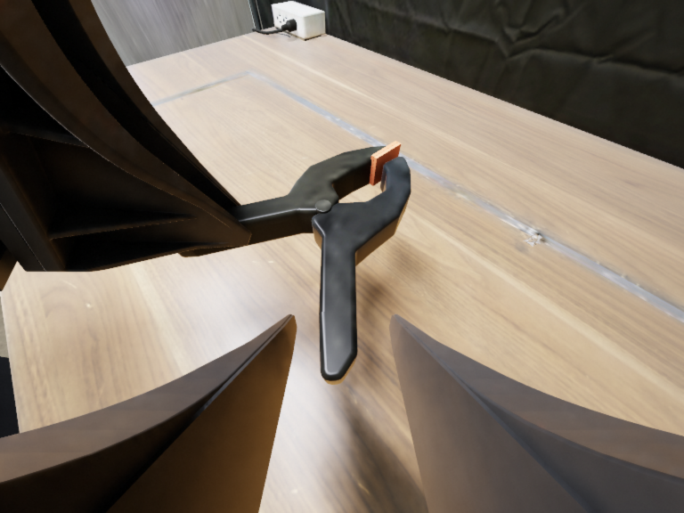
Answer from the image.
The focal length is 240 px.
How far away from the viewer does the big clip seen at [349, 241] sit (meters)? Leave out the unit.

0.130

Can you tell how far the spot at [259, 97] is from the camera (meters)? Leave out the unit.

0.457

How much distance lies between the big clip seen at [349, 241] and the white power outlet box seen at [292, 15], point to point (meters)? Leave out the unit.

0.765

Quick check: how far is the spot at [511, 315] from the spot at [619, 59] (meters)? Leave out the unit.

0.409

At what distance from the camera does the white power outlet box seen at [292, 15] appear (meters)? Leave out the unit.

0.596

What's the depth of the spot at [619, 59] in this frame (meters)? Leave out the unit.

0.329

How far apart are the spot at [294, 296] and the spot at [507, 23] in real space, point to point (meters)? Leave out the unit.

0.534

